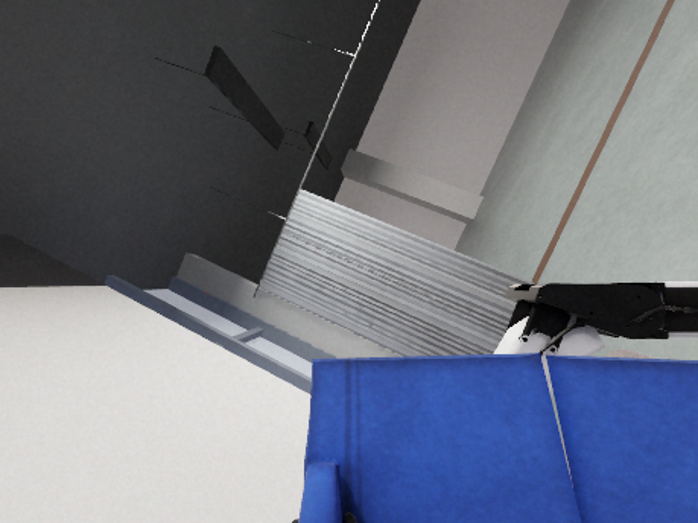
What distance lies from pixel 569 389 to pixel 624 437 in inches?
0.69

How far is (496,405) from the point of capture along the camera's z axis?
10.1 centimetres

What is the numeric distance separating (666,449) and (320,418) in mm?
105

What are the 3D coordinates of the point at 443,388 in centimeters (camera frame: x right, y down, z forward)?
(3.2, 4.6, 10.5)

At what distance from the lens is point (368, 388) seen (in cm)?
10.9

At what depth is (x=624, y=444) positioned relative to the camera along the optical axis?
95mm

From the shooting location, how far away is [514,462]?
94 millimetres

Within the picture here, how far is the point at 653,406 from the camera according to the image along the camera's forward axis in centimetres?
10.0

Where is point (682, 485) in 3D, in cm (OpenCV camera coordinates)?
(9.4, 6.6, 9.0)

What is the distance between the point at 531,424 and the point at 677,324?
376 millimetres

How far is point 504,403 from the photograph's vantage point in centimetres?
10.1

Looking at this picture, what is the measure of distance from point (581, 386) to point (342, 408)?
79mm

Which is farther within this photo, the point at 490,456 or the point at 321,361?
the point at 321,361

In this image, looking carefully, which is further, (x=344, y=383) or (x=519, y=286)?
(x=519, y=286)

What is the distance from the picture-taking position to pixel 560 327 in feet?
1.159

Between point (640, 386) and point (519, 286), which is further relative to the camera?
point (519, 286)

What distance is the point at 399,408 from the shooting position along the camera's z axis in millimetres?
105

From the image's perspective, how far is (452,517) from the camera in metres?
0.090

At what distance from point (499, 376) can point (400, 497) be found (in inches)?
2.00

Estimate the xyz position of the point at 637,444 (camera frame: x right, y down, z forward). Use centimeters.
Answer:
(8.6, 5.7, 9.5)

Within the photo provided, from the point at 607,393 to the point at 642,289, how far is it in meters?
0.317
